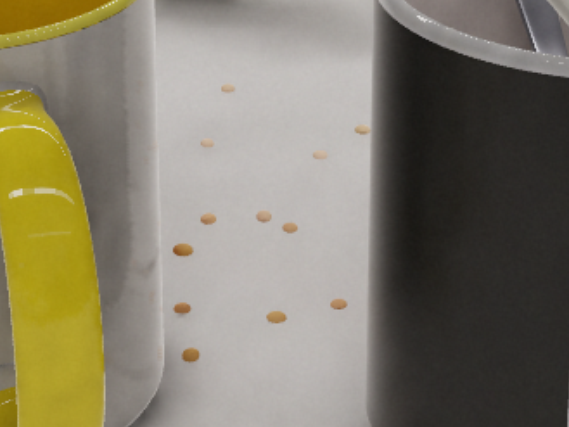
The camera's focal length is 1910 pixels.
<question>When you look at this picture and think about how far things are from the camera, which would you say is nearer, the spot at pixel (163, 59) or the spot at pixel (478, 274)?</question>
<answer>spot at pixel (478, 274)</answer>
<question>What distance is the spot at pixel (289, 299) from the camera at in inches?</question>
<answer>17.8</answer>
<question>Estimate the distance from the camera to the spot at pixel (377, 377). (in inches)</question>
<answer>15.3</answer>
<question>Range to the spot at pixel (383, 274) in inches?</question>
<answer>14.8</answer>
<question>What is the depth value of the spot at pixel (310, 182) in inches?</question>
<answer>20.0</answer>
